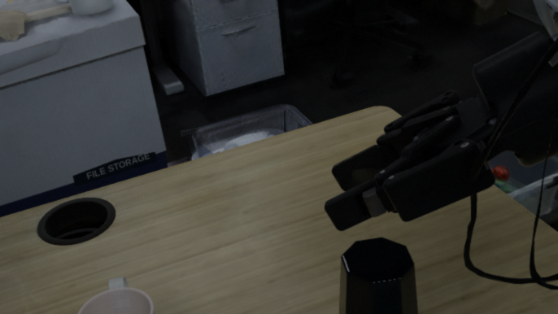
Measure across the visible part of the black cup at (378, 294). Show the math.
Physical span ≈ 5.9 cm
Edges: (339, 294), (416, 294)
Span in the image = 416 − 339 = 77 px
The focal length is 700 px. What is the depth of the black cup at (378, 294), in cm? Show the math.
Distance from the camera = focal length × physical span / span in the image = 700 × 5.9 / 77 = 53.6 cm
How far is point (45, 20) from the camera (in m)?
1.125
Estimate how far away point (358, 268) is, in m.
0.518
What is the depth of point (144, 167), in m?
1.211
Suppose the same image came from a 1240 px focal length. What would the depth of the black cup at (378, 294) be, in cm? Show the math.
Distance from the camera = focal length × physical span / span in the image = 1240 × 5.9 / 77 = 95.0 cm
